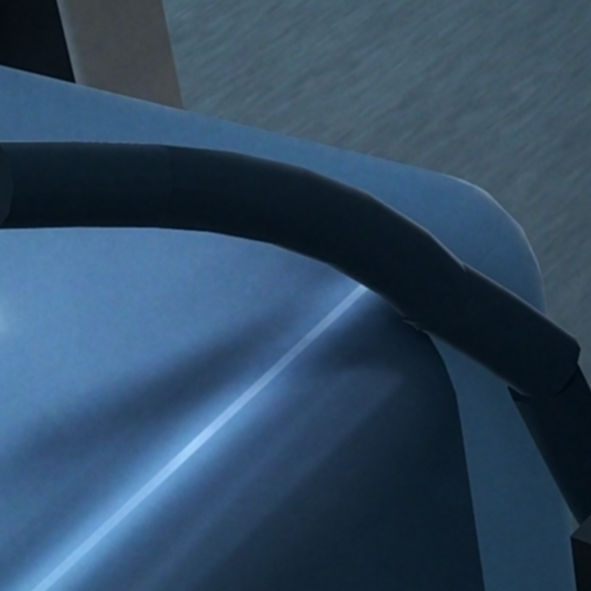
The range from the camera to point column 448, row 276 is 48.4 centimeters.
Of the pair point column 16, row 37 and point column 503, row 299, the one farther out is point column 16, row 37.
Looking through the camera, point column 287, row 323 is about 49.0 centimeters away.
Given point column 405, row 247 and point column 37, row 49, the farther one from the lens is point column 37, row 49.
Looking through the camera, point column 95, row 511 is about 45.1 centimeters away.
